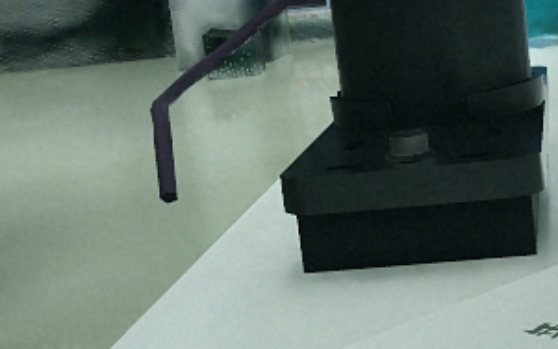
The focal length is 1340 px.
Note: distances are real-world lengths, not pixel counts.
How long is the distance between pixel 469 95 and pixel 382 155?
5.0 centimetres

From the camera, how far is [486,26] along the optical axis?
40.6cm

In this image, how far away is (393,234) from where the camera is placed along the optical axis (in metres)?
0.36

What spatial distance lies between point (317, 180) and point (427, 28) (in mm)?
79

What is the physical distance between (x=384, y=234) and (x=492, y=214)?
29 mm

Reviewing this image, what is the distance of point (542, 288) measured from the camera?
0.899ft

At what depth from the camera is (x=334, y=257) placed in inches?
14.25

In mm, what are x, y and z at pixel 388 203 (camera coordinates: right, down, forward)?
(28, 7, 345)

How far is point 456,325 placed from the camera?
0.26m

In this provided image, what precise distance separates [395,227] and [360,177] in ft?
0.07

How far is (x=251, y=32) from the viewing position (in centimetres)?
55.8

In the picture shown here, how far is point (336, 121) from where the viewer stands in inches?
17.07

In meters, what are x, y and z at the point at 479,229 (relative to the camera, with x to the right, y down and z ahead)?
(0.053, 0.014, 0.353)

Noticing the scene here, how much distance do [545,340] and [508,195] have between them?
0.334 ft

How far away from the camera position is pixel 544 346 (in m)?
0.24

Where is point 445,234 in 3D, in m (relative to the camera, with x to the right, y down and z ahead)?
(0.044, 0.016, 0.355)

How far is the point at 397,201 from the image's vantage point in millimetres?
345
